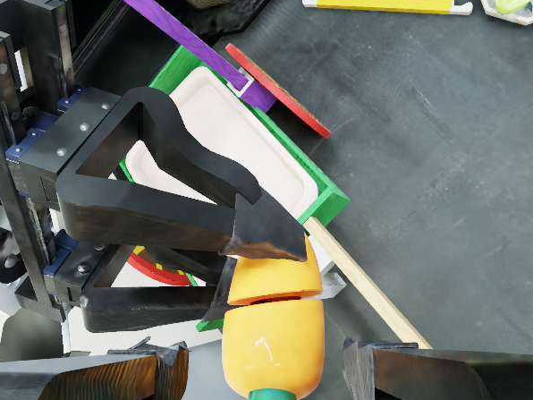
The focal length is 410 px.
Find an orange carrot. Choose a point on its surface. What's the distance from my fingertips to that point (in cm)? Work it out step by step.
Where the fingertips would meet: pixel (266, 354), depth ≈ 13.3 cm
Orange carrot: pixel (283, 366), depth ≈ 11.8 cm
Ahead = object depth − fingertip depth = 11.8 − 13.3 = -1.5 cm
Right of the fingertips ≈ 0.5 cm
Down from the fingertips ≈ -0.3 cm
Total distance = √(ahead² + right² + down²) = √((-1.5)² + 0.5² + (-0.3)²) = 1.6 cm
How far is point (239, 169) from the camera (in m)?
0.140
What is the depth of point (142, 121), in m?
0.146
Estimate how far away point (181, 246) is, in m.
0.129
